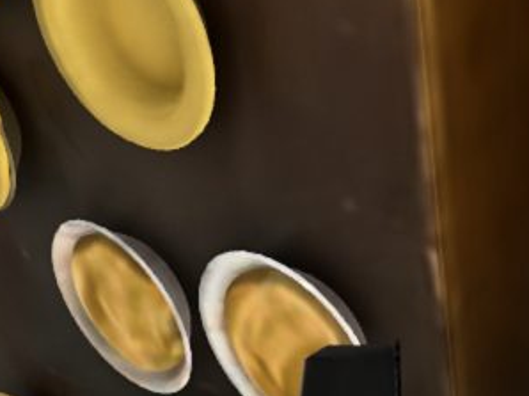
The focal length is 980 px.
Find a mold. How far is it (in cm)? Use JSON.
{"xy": [150, 320], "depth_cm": 35.4}
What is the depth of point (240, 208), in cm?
31.3
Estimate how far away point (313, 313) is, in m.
0.289
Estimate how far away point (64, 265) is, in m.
0.381
